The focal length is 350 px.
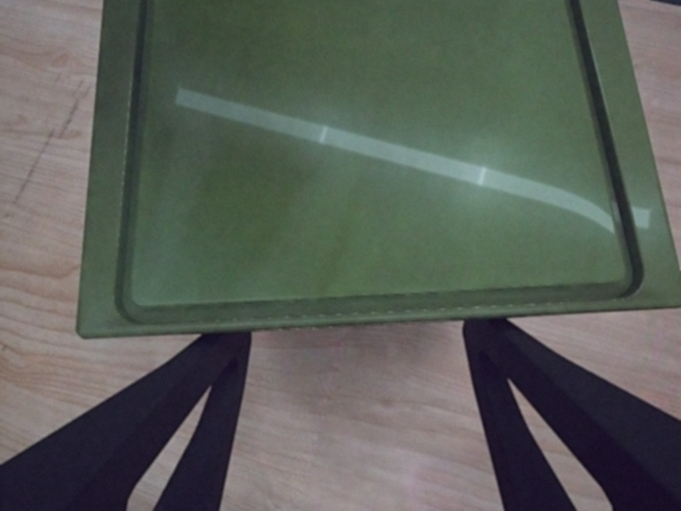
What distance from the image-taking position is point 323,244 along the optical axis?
0.08 metres

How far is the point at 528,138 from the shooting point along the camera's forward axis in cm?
8.5

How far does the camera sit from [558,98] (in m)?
0.09

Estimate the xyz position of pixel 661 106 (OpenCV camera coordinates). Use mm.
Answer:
(246, -114, 268)

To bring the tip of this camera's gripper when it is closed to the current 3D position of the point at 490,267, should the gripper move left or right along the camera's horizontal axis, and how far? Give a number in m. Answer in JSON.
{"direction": "right", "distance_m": 0.030}

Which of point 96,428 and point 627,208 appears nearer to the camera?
point 96,428

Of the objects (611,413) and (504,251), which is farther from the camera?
(504,251)

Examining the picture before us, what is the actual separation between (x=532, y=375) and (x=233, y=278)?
66 millimetres

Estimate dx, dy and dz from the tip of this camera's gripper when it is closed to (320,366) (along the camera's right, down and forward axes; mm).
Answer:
(-18, 53, 116)

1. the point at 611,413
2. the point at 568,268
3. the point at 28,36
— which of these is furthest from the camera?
the point at 28,36

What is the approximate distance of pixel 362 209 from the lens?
82mm

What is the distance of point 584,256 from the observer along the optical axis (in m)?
0.08

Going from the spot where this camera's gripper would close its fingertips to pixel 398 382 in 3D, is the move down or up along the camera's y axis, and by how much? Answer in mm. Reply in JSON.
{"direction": "down", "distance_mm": 62}

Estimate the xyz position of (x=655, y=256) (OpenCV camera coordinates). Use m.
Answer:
(0.071, 0.000, 0.079)

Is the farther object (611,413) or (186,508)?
(186,508)

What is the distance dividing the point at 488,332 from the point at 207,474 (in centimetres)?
8.0

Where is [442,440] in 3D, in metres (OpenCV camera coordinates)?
(0.063, 0.114, 0.215)

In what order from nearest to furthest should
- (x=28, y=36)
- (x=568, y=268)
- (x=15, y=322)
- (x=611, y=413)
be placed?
(x=611, y=413), (x=568, y=268), (x=15, y=322), (x=28, y=36)

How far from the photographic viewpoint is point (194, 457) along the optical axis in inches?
3.52

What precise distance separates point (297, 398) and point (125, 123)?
0.610 ft

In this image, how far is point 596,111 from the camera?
8.9 centimetres

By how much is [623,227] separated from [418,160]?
0.167ft

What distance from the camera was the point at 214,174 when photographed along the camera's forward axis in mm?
85

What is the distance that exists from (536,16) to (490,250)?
6.5 cm

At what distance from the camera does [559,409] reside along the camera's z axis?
6.2 cm

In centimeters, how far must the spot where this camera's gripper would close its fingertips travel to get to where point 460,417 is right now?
15.2
